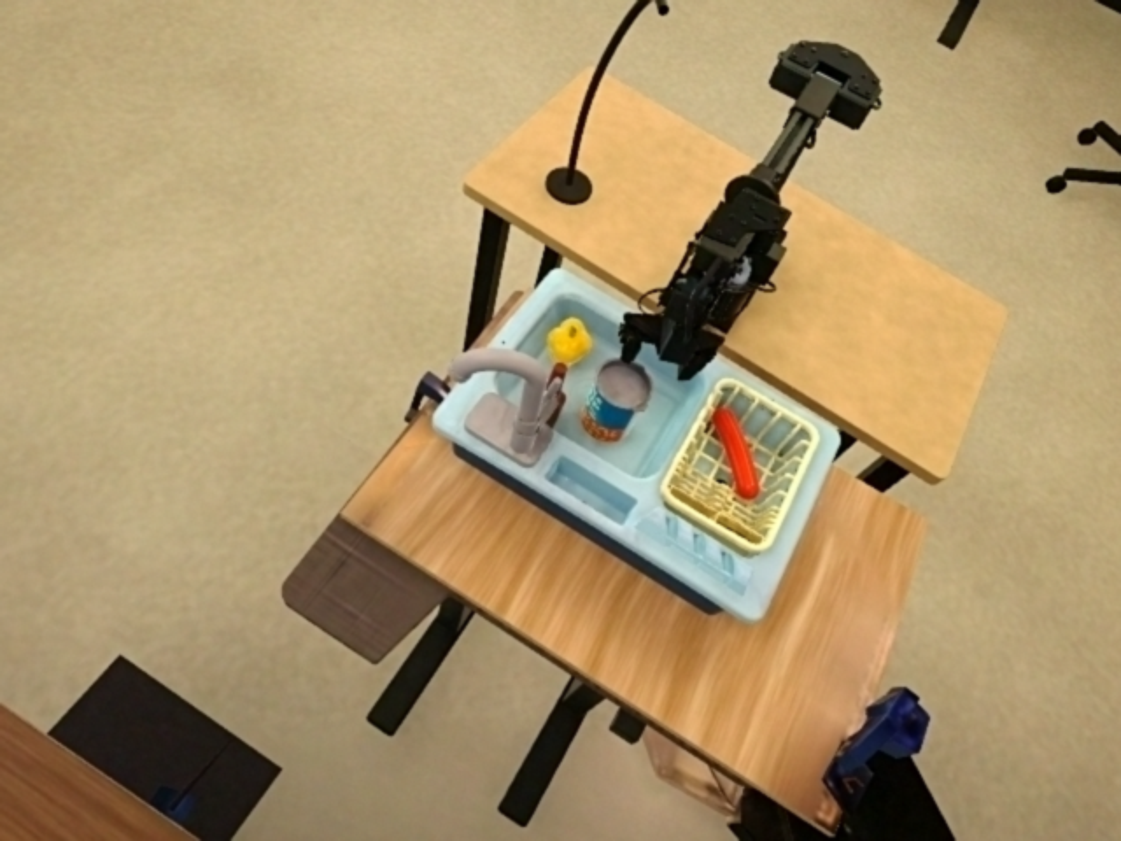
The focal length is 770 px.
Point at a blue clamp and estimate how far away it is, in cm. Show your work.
Pixel: (895, 717)
Edges: (828, 790), (919, 705)
Apparent size = √((919 − 828)² + (790 − 705)²) = 125 px
Real size ≈ 12.4 cm
Distance from the camera = focal length × real size ÷ apparent size = 770 × 12.4 ÷ 125 = 76.4 cm
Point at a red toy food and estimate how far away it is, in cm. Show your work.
Pixel: (747, 480)
Edges: (720, 408), (753, 499)
Apparent size = √((753 − 720)² + (499 − 408)²) = 97 px
Real size ≈ 11.4 cm
Distance from the camera = focal length × real size ÷ apparent size = 770 × 11.4 ÷ 97 = 90.5 cm
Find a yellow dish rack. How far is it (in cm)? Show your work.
Pixel: (733, 540)
Edges: (686, 438), (793, 498)
Apparent size = √((793 − 686)² + (498 − 438)²) = 123 px
Real size ≈ 13.0 cm
Distance from the camera = focal length × real size ÷ apparent size = 770 × 13.0 ÷ 123 = 81.4 cm
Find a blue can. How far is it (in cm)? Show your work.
Pixel: (601, 419)
Edges: (585, 402), (628, 432)
Apparent size = √((628 − 585)² + (432 − 402)²) = 52 px
Real size ≈ 6.0 cm
Distance from the camera = focal length × real size ÷ apparent size = 770 × 6.0 ÷ 52 = 88.8 cm
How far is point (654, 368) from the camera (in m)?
0.944
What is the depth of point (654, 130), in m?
1.266
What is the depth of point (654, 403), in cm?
92.7
